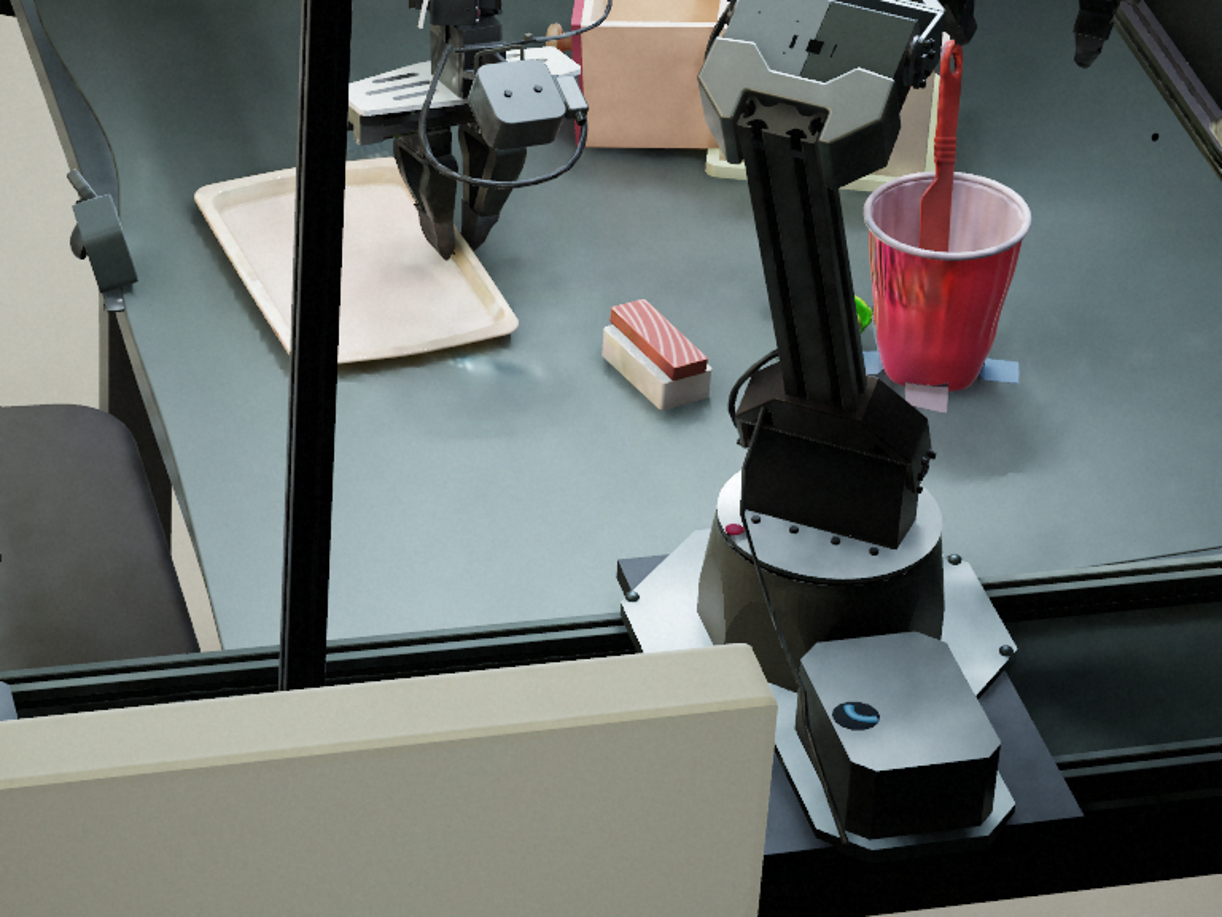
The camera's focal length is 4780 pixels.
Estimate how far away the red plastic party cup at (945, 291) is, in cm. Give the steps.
Actual size ≈ 8.2 cm
Opposite edges: (872, 291), (1007, 292)
Apparent size = √((1007 - 872)² + (292 - 291)²) = 135 px
Depth = focal length × actual size / apparent size = 4780 × 8.2 / 135 = 290.3 cm
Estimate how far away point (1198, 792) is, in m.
2.593
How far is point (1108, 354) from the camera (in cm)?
295.2
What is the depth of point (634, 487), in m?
2.800
